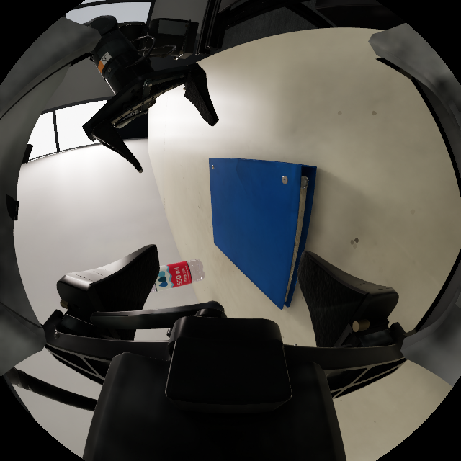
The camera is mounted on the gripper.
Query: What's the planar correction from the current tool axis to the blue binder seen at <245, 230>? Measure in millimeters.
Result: right by 18 millimeters / down by 20 millimeters
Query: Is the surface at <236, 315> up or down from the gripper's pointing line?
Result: down
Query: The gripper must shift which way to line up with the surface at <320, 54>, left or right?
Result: right
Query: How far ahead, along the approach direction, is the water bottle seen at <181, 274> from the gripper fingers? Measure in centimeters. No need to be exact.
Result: 25 centimeters
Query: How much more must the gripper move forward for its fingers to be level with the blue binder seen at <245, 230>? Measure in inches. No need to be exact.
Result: 4 inches
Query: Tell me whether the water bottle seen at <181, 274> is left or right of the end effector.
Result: left
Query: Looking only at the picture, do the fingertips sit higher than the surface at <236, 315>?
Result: yes
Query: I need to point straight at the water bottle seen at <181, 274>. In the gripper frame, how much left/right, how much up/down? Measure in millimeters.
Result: left by 125 millimeters / down by 206 millimeters
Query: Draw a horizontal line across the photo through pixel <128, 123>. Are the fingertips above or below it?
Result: below
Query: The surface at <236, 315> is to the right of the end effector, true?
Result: yes
